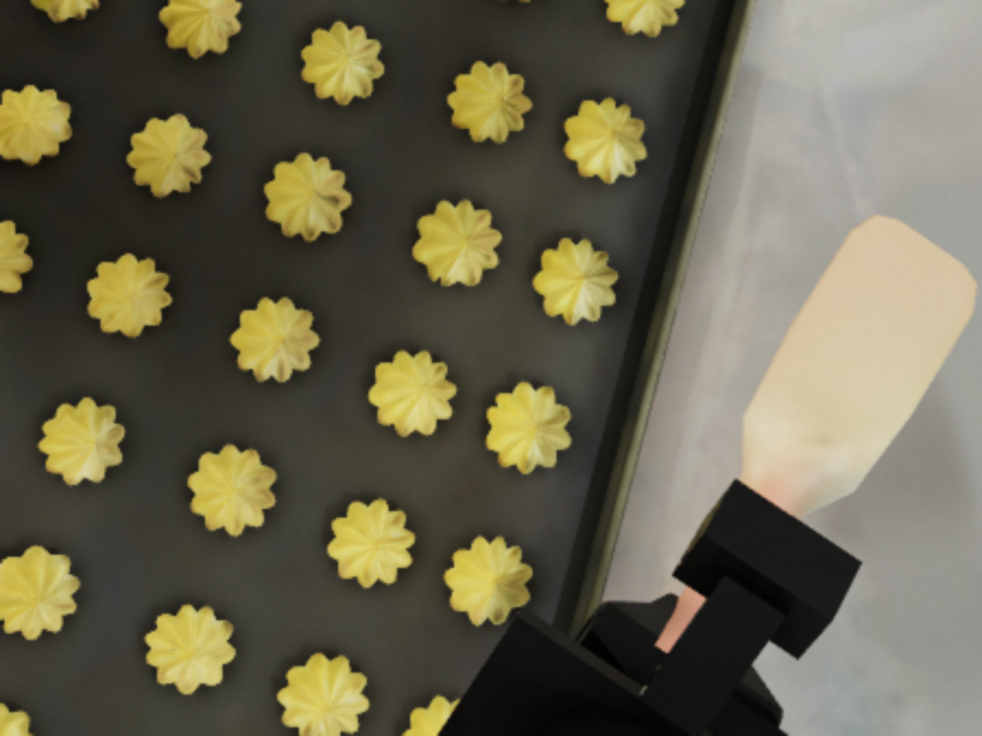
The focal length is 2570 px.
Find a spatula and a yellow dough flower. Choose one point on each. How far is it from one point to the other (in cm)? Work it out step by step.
Spatula: pixel (873, 372), depth ~ 84.7 cm
Yellow dough flower: pixel (334, 60), depth ~ 104.5 cm
Offset in the image plane ~ 22.9 cm
Depth offset = 104.5 - 84.7 = 19.8 cm
Straight-line distance = sqrt(offset in the image plane**2 + depth offset**2) = sqrt(22.9**2 + 19.8**2) = 30.3 cm
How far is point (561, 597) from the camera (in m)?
1.026
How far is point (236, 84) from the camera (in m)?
1.058
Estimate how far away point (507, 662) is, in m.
0.736
